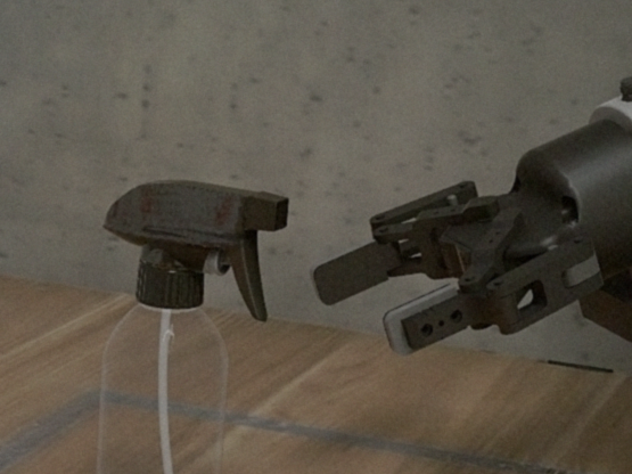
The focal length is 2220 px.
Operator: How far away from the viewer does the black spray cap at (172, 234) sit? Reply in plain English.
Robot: In this image, the depth of the black spray cap at (172, 234) is roughly 102.3cm.
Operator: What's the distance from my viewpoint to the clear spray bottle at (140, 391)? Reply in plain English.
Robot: The clear spray bottle at (140, 391) is at a depth of 102.6cm.
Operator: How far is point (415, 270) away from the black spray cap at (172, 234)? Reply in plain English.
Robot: The direct distance between point (415, 270) and the black spray cap at (172, 234) works out to 16.3cm.
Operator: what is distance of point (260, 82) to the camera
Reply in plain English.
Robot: Point (260, 82) sits 149.3cm from the camera.
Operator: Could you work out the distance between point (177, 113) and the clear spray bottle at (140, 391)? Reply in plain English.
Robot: The Euclidean distance from point (177, 113) to the clear spray bottle at (140, 391) measures 51.5cm.
